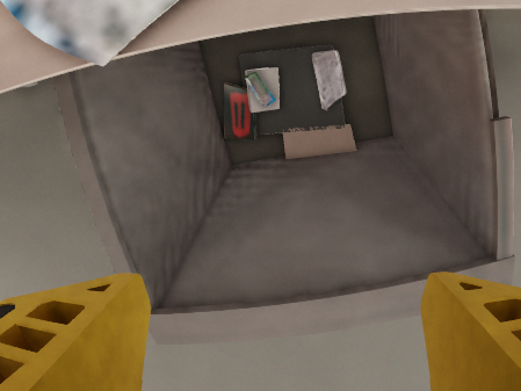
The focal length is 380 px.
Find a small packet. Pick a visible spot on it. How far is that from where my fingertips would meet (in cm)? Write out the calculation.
Where the fingertips would meet: pixel (285, 290), depth ~ 9.1 cm
Small packet: pixel (330, 79), depth ~ 78.6 cm
Forward = object depth - fingertip depth = 78.6 - 9.1 = 69.5 cm
Right of the fingertips ~ 8.2 cm
Down from the fingertips ~ -19.5 cm
Straight-line distance = sqrt(forward**2 + right**2 + down**2) = sqrt(69.5**2 + 8.2**2 + (-19.5)**2) = 72.6 cm
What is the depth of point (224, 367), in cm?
129.4
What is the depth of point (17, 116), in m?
1.009
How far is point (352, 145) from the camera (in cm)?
84.6
